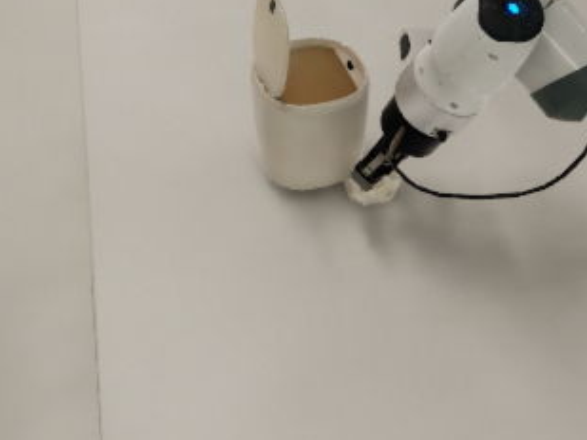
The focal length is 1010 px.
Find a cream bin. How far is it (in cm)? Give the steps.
Pixel: (318, 90)
Endpoints: (251, 88), (369, 88)
Apparent size = 369 - 251 = 118 px
Actual size ≈ 13.7 cm
Depth = focal length × actual size / apparent size = 1010 × 13.7 / 118 = 117.3 cm
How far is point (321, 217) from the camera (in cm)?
121.1
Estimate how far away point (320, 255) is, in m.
1.17
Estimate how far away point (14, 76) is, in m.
1.34
